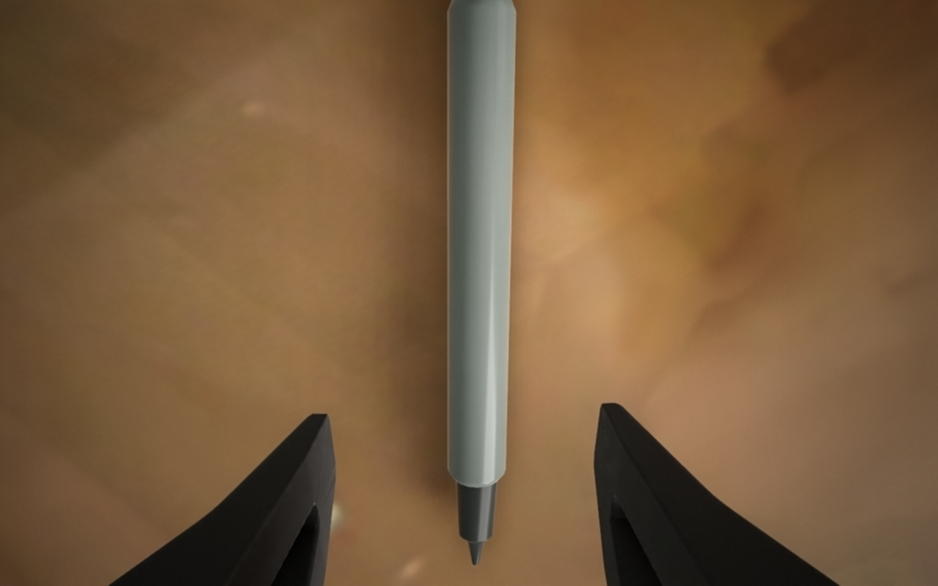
[request] What's the distance from the claw tips to the grey pen?
[reply] Approx. 0.047 metres
[request] How far is point [492, 0] from the end of the gripper fingers?
[reply] Approx. 0.081 metres
[request] I need to know whether point [460, 423] is less than 0.02 metres from the hand's fingertips. (yes/no)
[reply] No
[request] What about point [467, 108], within 0.031 metres of the jaw tips? (yes/no)
[reply] No
